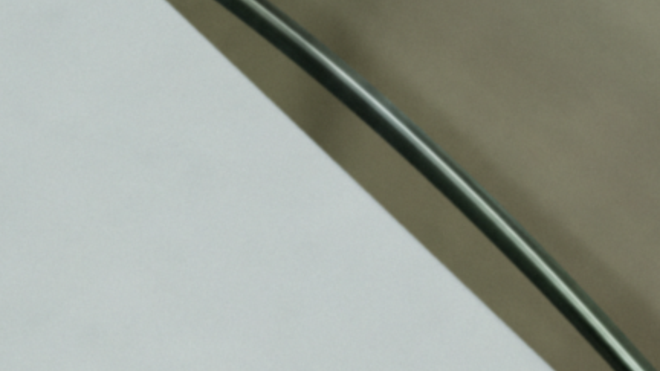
(1) Is the separation between the surface at 228,203 and the camera under 200 centimeters?
Solution: yes
(2) Please estimate how far the surface at 408,84 lies from the surface at 362,228. Use centimeters. Just the number.
Solution: 114.1
(3) What depth does the camera see the surface at 454,234 at (centimeters)? Just the number.
Solution: 205.2
(4) Compared with the surface at 139,304, is the surface at 408,84 closer to the camera?
Solution: no
(5) does the surface at 466,296 sit further than 230 centimeters away from the lens
Solution: no
(6) How far into the scene is the surface at 173,98, counting from the camera (centimeters)? Just the number.
Solution: 104.7
(7) How far apart are the surface at 173,98 and the surface at 454,234 in real space, point to point (centimeters)? Just the number.
Solution: 102.2
